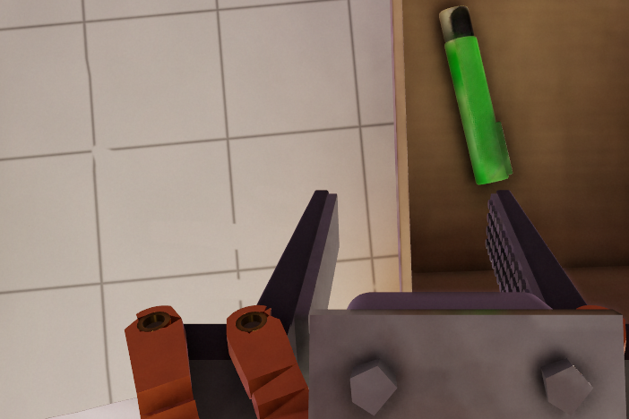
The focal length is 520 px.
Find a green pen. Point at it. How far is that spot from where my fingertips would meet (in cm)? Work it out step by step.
Where the fingertips would meet: at (411, 216), depth: about 17.7 cm
Green pen: at (487, 154), depth: about 31.7 cm
Forward = object depth - fingertip depth = 31.7 - 17.7 = 14.0 cm
Right of the fingertips: about 5.1 cm
Down from the fingertips: about -1.7 cm
Distance = sqrt(forward^2 + right^2 + down^2) = sqrt(14.0^2 + 5.1^2 + (-1.7)^2) = 15.0 cm
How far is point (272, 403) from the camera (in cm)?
8.4
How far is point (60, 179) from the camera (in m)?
1.341
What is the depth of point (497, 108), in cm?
33.7
